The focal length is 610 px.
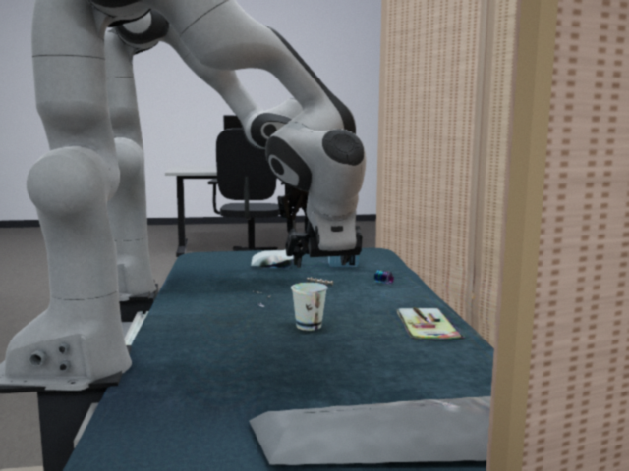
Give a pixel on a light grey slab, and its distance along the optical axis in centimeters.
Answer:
(448,429), 82.0 centimeters

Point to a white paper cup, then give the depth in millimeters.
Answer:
[310,292], 1250 millimeters

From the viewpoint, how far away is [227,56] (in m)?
0.977

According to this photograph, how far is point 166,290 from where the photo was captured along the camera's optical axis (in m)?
1.568

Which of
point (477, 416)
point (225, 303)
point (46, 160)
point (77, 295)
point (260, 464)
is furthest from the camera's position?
point (225, 303)

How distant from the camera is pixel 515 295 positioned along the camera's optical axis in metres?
0.616

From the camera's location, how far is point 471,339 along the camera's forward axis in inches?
48.75

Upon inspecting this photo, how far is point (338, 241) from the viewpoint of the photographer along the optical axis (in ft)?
3.417

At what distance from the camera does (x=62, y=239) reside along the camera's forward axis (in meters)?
0.968

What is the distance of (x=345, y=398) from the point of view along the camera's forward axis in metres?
0.967

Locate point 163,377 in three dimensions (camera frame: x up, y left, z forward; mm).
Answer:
(-243, 258, 1043)

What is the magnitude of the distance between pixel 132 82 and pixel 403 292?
2.772ft

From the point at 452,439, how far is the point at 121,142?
98.6cm

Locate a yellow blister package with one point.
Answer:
[415,322]

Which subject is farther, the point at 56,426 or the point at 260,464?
the point at 56,426

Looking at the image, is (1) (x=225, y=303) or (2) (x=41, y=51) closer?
(2) (x=41, y=51)

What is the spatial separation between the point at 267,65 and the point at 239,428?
23.49 inches

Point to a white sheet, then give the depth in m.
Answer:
(276, 261), 1.811 m

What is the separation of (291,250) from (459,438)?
1.619 ft

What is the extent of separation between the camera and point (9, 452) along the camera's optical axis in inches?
85.77

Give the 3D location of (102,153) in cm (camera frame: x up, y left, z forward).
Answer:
(13.8, 35.6, 102.7)
